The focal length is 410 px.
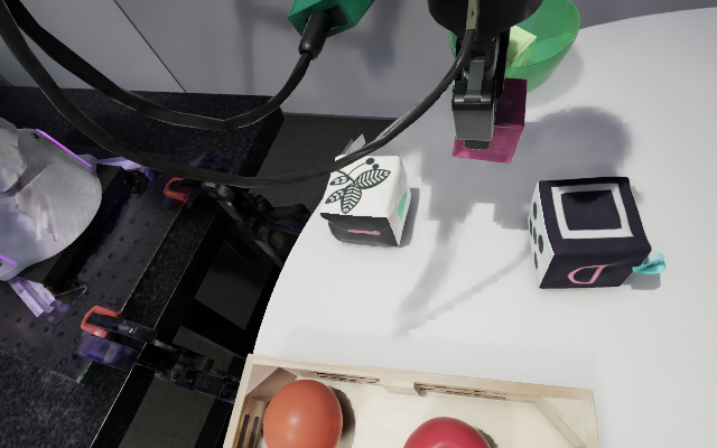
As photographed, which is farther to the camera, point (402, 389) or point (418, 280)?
point (418, 280)

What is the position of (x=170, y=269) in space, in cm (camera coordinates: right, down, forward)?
(-22.9, 5.5, 49.9)

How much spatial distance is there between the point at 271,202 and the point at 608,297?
129.3 cm

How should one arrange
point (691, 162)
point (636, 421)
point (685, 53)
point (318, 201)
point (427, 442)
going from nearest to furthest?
point (427, 442)
point (636, 421)
point (691, 162)
point (685, 53)
point (318, 201)

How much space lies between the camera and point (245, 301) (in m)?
1.353

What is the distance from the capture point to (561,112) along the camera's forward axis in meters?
0.519

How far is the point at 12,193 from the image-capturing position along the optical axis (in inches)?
17.32

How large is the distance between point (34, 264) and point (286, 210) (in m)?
0.306

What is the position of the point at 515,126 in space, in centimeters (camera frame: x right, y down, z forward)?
(12.9, -8.0, 33.5)

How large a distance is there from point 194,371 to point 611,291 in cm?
46.4

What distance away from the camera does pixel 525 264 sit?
16.98 inches

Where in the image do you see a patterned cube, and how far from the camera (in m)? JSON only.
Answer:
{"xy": [588, 236], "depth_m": 0.346}

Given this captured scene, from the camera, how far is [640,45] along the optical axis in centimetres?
54.3

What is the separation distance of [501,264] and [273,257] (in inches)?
13.99

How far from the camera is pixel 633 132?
48.0 centimetres

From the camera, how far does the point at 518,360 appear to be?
0.387 metres

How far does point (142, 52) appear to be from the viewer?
170.0 cm

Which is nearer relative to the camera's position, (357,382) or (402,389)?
(402,389)
